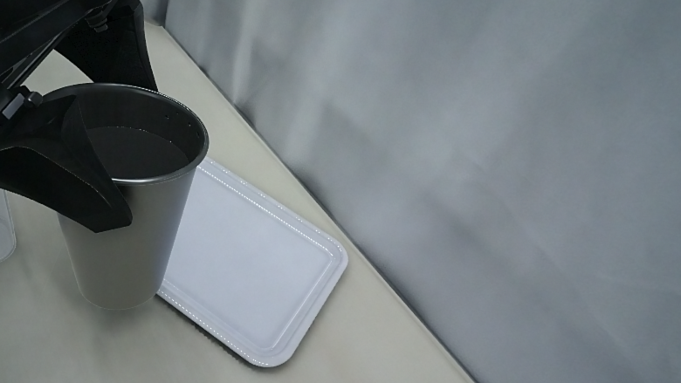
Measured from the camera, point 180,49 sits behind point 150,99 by 474 millimetres.
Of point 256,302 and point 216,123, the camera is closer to point 256,302.
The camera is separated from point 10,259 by 301 millimetres.
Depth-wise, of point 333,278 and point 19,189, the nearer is point 19,189.
